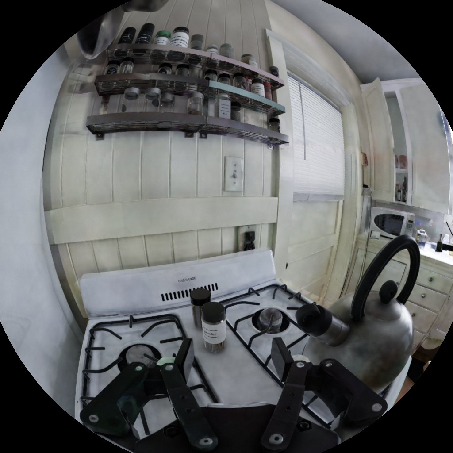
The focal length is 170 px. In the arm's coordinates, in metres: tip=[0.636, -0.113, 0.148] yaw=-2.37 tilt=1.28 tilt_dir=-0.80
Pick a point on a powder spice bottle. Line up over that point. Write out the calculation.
Powder spice bottle: pixel (216, 316)
Spot straight below the gripper: (230, 402)
Error right in the picture ≈ -0.021 m
Error up in the picture ≈ 0.111 m
Picture right, in the arm's axes = (cos(yaw), sin(yaw)) = (cos(-2.37), sin(-2.37)) = (-0.717, -0.697)
Picture up, in the arm's axes = (-sin(yaw), cos(yaw)) = (0.697, -0.717)
Move = error right * picture right + error up * picture up = -0.021 * (-0.717, -0.697) + 0.111 * (0.697, -0.717) = (0.092, -0.065) m
New position = tip + move = (0.636, -0.113) + (0.092, -0.065) = (0.728, -0.178) m
Distance to move = sqrt(0.092^2 + (-0.065)^2) = 0.113 m
Lined up before the move (within 0.02 m)? 0.113 >= 0.02, so no
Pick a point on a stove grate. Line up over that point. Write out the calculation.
Stove grate: pixel (88, 348)
Spot straight below the gripper: (230, 402)
Error right in the picture ≈ -0.271 m
Error up in the picture ≈ 0.032 m
Picture right, in the arm's axes = (cos(yaw), sin(yaw)) = (cos(-2.37), sin(-2.37)) = (-0.717, -0.697)
Picture up, in the arm's axes = (-sin(yaw), cos(yaw)) = (0.697, -0.717)
Move = error right * picture right + error up * picture up = -0.271 * (-0.717, -0.697) + 0.032 * (0.697, -0.717) = (0.217, 0.166) m
New position = tip + move = (0.636, -0.113) + (0.217, 0.166) = (0.853, 0.053) m
Distance to move = sqrt(0.217^2 + 0.166^2) = 0.273 m
Lined up before the move (within 0.02 m)? 0.273 >= 0.02, so no
